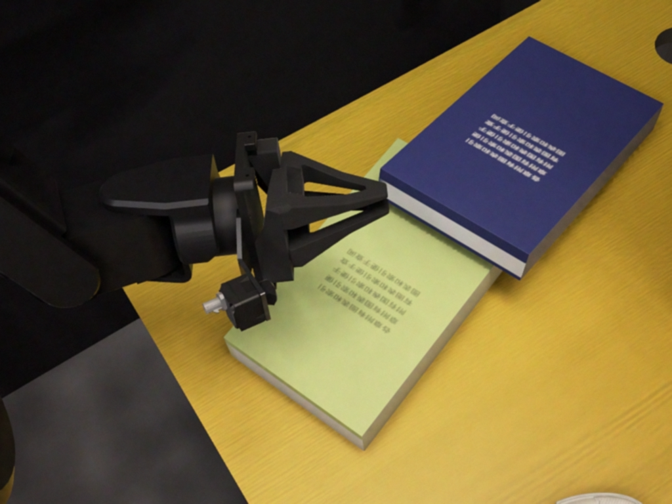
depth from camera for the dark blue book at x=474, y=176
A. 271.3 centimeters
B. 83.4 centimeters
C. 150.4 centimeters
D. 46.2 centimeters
B.
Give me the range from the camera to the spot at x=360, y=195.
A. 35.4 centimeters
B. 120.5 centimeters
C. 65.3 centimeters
C.
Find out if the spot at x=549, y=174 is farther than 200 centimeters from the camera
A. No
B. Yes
A.
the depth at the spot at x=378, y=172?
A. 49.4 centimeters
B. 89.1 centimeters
B.
